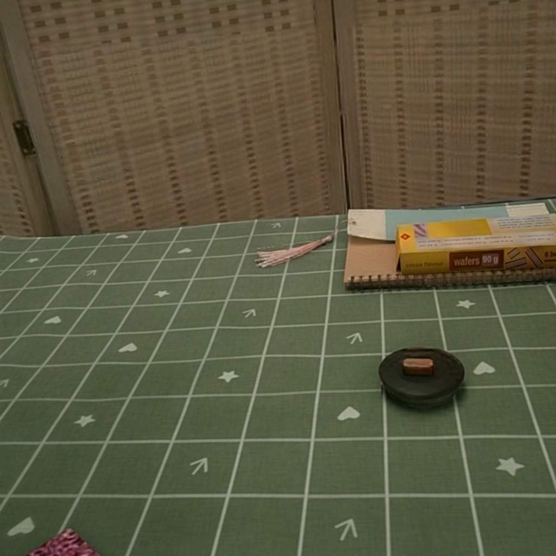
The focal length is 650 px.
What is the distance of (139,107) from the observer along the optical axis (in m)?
0.853

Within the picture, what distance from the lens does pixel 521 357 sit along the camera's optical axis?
1.556 ft

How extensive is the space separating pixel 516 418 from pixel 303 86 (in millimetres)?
630

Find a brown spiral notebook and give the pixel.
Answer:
(365, 256)

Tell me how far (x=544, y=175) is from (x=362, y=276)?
0.391m

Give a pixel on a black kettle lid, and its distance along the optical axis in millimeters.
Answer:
(408, 373), 444 millimeters

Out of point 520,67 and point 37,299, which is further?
point 520,67

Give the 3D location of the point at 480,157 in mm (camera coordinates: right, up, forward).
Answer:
(276, 164, 880)

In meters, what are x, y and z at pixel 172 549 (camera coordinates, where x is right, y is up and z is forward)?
(-0.059, -0.151, 0.359)

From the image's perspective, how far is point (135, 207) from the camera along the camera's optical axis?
2.961ft

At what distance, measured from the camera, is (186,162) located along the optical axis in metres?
0.903

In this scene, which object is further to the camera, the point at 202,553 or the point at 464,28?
the point at 464,28

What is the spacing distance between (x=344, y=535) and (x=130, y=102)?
0.659 m

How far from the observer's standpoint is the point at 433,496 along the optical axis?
0.369 meters

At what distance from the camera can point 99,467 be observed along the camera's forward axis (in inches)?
16.82

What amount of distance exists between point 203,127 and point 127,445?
21.75 inches

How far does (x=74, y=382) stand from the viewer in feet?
1.712

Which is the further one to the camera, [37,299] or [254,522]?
[37,299]

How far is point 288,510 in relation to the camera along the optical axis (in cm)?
37.4

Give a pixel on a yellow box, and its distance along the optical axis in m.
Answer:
[422,247], 0.582 m
